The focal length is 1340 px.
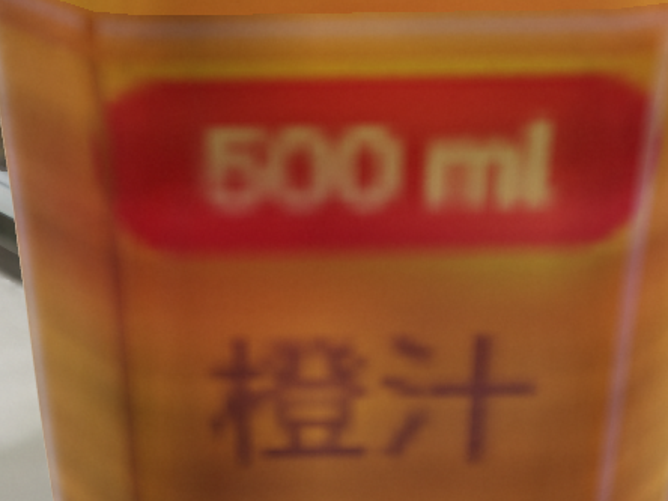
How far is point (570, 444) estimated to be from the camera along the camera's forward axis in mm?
113

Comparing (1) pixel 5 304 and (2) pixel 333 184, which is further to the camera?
(1) pixel 5 304

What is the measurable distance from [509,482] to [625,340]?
0.053 ft

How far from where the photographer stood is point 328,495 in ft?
0.38

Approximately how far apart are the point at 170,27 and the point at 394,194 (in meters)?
0.02

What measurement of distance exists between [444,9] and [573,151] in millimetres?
15

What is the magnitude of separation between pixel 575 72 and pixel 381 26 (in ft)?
0.05

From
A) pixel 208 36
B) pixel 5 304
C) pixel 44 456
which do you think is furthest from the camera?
pixel 5 304

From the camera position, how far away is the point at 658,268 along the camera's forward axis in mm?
109

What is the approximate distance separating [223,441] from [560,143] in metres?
0.04

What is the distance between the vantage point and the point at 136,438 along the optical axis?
0.11 metres

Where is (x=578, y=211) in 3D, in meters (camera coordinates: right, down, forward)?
(0.018, -0.003, 0.102)

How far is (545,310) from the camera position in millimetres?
106

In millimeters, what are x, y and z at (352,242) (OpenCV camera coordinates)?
(1, -1, 103)

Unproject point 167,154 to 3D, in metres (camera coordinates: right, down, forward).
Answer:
(-0.012, -0.007, 0.098)

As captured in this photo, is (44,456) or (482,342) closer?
(482,342)

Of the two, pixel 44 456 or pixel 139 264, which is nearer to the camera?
pixel 139 264

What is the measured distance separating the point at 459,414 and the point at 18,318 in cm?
170.2

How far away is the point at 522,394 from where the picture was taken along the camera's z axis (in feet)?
0.36

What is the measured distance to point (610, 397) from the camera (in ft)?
0.37

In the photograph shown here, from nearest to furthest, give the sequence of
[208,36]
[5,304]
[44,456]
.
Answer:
[208,36], [44,456], [5,304]

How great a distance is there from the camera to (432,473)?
0.11m

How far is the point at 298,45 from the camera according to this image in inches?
3.71
